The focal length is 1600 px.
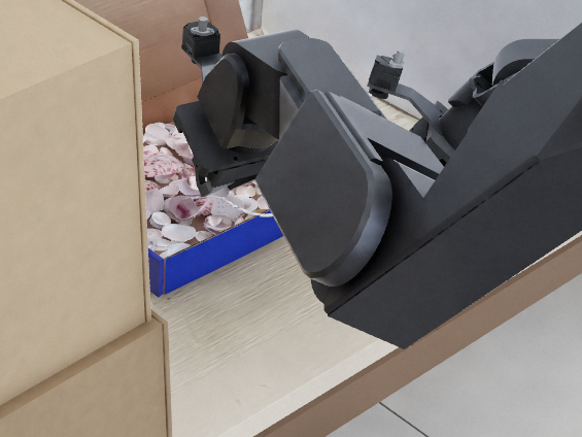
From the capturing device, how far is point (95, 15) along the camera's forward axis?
99.0 centimetres

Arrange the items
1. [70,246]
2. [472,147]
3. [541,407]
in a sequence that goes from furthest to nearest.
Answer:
[541,407], [70,246], [472,147]

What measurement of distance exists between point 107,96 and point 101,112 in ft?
0.04

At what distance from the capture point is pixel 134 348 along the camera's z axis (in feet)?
3.60

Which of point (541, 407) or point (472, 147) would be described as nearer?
point (472, 147)

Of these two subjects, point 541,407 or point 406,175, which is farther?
point 541,407

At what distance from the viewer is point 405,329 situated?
100.5 centimetres

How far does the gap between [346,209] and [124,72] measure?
0.16 m

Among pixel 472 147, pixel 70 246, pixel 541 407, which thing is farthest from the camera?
pixel 541 407

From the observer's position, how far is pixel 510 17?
153.9 cm

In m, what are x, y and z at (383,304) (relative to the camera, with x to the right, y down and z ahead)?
(0.057, 0.053, 0.984)

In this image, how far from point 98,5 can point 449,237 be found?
718 millimetres

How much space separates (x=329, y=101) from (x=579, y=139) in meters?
0.26

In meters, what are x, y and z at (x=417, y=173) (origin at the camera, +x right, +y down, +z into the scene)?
(0.079, -0.028, 0.996)

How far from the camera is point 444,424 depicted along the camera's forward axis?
2.39 m

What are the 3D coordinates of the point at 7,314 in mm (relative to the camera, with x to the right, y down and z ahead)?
(-176, 60, 997)

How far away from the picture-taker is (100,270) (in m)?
1.05

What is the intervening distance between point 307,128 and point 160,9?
0.57 metres

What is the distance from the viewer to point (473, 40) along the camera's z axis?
1.58m

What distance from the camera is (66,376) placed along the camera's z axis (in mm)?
1060

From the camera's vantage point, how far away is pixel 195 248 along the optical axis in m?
1.41

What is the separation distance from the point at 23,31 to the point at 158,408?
317mm
